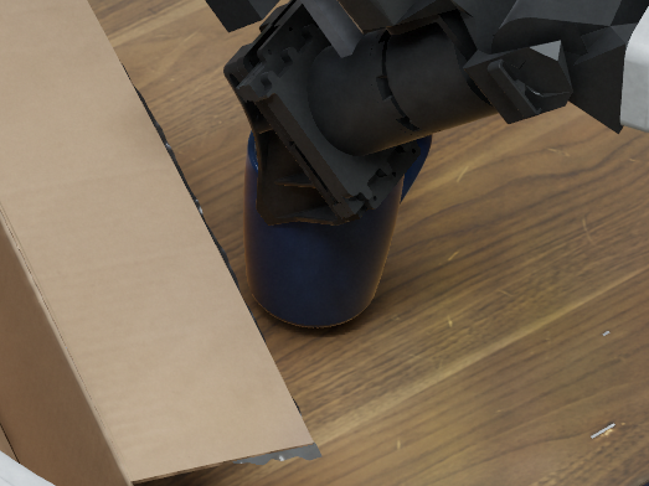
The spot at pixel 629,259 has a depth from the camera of 174 cm.
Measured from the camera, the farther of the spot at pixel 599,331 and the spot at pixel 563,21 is the spot at pixel 599,331.
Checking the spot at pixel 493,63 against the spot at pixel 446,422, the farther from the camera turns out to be the spot at pixel 446,422.
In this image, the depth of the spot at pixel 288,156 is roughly 155 cm.
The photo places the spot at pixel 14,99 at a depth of 156 cm.
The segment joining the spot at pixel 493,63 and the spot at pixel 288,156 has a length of 19 cm.
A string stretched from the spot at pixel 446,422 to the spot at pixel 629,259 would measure 17 cm.
